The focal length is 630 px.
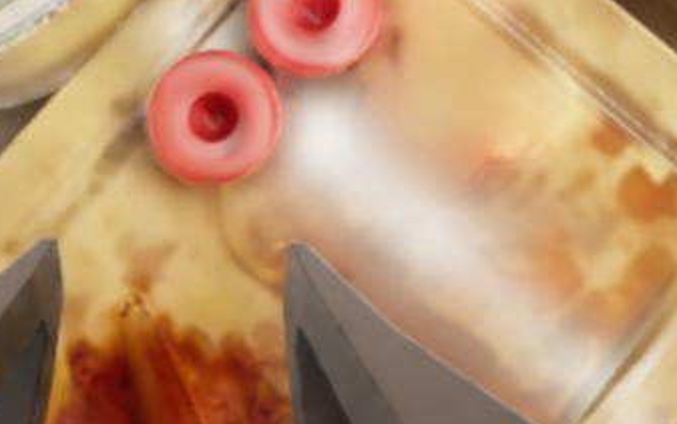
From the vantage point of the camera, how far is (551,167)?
7.80 inches

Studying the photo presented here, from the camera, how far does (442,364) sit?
7.8 cm

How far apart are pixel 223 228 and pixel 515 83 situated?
93 mm

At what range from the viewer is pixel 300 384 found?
105mm

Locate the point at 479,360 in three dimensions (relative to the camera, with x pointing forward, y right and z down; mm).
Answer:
(192, 35, 41)

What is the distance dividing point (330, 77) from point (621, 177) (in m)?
0.087

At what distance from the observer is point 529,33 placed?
0.644 ft

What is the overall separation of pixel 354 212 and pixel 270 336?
0.137 ft

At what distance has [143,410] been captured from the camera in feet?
0.548

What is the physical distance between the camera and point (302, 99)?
0.586ft

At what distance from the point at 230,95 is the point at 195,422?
0.089m

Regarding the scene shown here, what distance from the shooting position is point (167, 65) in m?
0.169

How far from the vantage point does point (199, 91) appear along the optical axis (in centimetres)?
15.5

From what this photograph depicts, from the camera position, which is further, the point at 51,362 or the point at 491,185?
the point at 491,185

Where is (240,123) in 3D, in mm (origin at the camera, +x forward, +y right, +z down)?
(158, -26, -23)

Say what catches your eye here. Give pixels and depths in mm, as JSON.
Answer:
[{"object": "round red food", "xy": [205, 135], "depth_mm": 163}]
